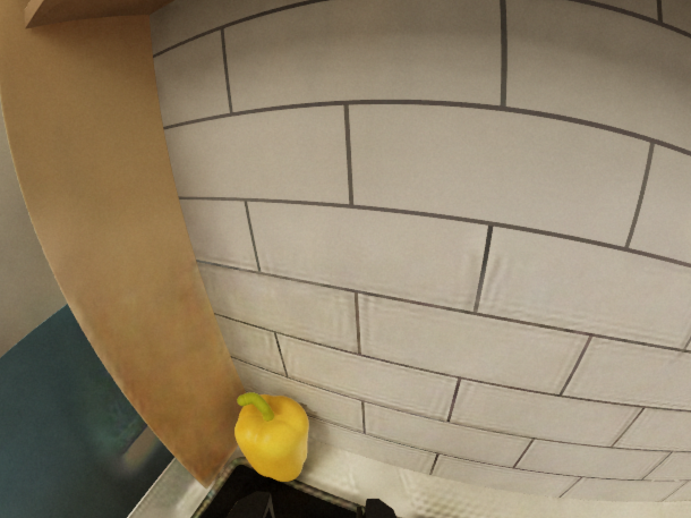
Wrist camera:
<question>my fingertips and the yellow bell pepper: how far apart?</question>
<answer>78 mm</answer>
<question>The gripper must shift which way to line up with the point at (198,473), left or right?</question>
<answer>Left</answer>
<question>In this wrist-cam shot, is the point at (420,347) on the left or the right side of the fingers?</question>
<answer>Right</answer>
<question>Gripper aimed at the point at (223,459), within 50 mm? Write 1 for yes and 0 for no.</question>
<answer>0</answer>
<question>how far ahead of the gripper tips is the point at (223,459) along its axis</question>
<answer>95 mm</answer>
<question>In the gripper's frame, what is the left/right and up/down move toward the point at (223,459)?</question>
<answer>Left by 82 mm / down by 62 mm</answer>
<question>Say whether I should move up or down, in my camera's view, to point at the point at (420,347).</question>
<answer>Up</answer>
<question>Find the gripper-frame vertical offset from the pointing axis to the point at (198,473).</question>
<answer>Down by 56 mm</answer>
